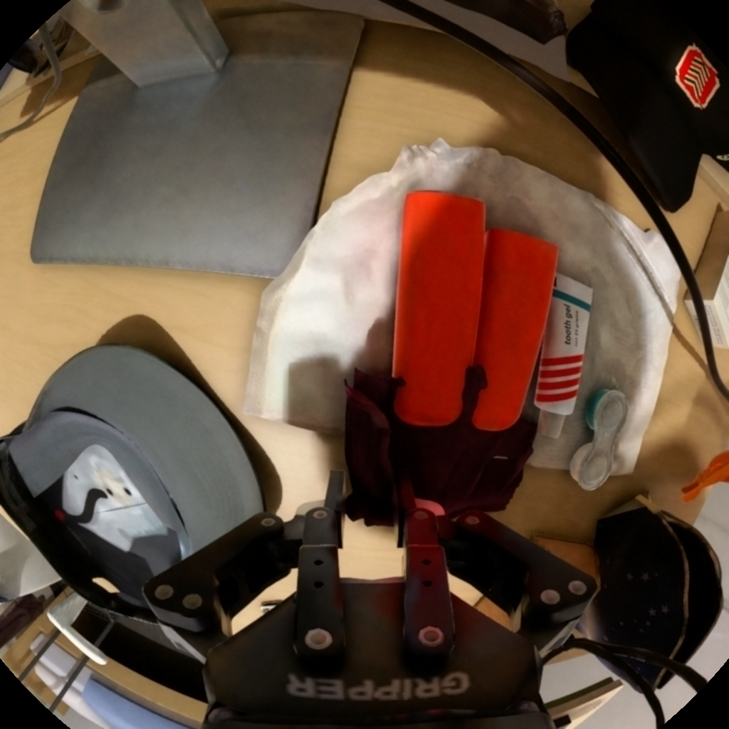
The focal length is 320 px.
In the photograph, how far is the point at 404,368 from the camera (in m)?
0.15

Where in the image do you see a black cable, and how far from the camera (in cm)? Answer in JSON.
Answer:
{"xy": [462, 34], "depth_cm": 7.1}

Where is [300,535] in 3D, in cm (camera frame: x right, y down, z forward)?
(-2.4, 6.2, 10.5)

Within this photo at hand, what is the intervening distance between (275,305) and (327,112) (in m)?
0.12

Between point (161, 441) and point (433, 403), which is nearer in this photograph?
point (433, 403)

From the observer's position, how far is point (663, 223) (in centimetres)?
7.9

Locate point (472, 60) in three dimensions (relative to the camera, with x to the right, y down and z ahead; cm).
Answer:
(7.2, -20.4, 13.9)

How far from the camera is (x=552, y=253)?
0.14 meters

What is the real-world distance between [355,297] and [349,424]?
6.4 cm

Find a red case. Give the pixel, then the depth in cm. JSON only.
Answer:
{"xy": [431, 337], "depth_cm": 14.4}

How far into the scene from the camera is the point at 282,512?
184mm

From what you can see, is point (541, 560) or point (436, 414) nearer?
point (541, 560)

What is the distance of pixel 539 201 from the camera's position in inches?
5.96

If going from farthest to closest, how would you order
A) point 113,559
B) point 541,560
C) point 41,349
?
point 113,559 > point 41,349 > point 541,560

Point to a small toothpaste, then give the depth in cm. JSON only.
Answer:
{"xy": [569, 298], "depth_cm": 15.5}

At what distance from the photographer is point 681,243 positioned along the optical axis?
0.15m

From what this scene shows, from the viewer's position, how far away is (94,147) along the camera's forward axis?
0.14 meters

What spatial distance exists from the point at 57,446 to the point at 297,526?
0.620ft

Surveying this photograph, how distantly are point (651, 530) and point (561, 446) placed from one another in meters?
0.10

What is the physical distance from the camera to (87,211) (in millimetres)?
146
